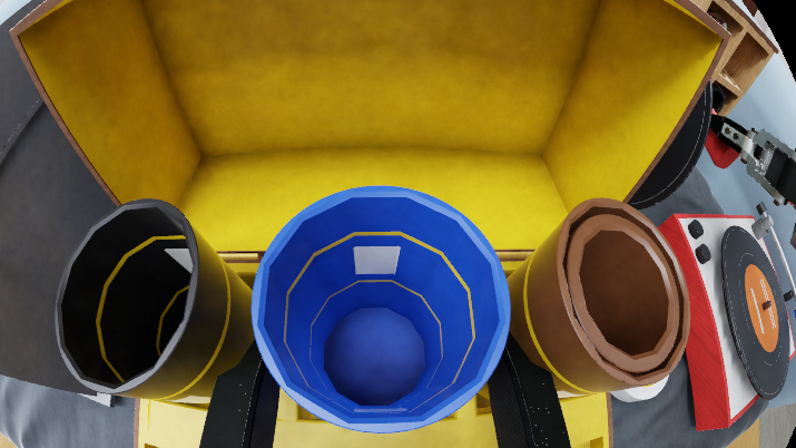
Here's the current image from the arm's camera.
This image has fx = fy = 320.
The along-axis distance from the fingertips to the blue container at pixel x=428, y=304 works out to 1.4 centimetres.
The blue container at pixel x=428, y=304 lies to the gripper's right.
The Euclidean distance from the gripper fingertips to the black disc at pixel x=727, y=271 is 29.6 centimetres.
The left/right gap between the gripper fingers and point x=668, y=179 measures 17.9 centimetres to the right.
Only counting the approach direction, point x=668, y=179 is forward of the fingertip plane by 5.2 centimetres.
